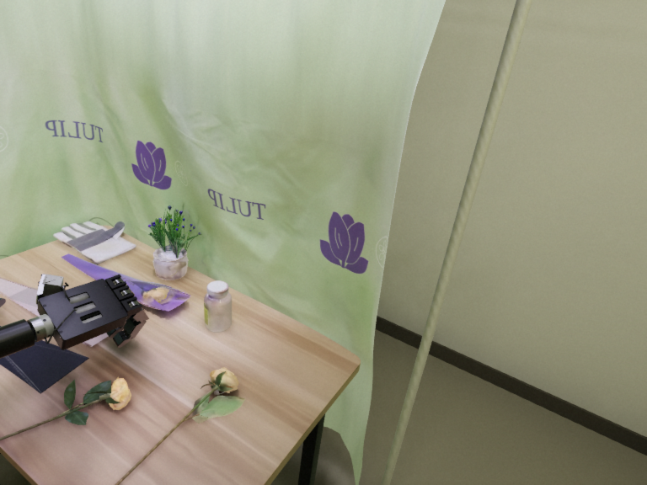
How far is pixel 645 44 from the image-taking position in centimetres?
132.5

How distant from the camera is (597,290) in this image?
1648 mm

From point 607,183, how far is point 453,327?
895 mm

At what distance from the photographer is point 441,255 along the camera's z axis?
6.376 feet

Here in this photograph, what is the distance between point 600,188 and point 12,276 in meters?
1.869

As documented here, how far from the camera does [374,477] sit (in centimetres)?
155.3

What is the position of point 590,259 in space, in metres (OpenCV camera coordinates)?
(1.005, 0.065, 1.624)

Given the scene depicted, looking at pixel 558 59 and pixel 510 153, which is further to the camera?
pixel 510 153

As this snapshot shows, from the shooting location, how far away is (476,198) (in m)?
1.769

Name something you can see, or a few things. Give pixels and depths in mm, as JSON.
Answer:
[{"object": "purple bouquet sleeve", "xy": [146, 289], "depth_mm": 1103}, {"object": "flower pot", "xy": [165, 261], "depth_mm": 1174}, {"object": "translucent jar", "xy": [212, 318], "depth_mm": 1020}, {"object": "yellow rose", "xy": [120, 389], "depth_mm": 827}]

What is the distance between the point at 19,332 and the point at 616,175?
1.742 meters

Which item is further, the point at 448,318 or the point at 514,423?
the point at 448,318

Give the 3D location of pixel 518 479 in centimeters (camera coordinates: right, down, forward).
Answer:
(72.8, 88.5, 160.9)

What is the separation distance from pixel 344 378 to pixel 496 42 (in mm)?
1297

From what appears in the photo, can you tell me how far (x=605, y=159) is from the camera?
1.486m

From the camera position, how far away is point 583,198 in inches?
61.56

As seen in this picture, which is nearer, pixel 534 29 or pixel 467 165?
pixel 534 29

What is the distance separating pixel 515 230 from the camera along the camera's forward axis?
1731mm
